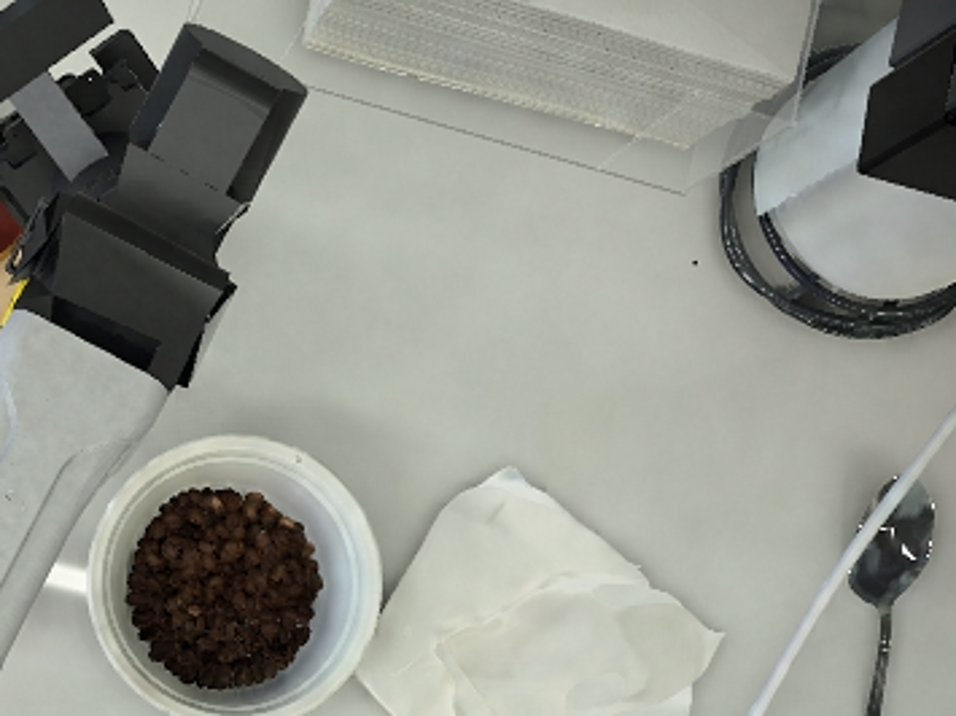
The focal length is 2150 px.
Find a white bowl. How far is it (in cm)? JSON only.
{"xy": [297, 496], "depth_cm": 115.7}
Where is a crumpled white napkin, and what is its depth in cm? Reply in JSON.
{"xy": [480, 660], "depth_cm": 119.5}
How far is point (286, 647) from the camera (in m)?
1.168
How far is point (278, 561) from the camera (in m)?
1.168
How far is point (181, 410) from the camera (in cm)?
118.3
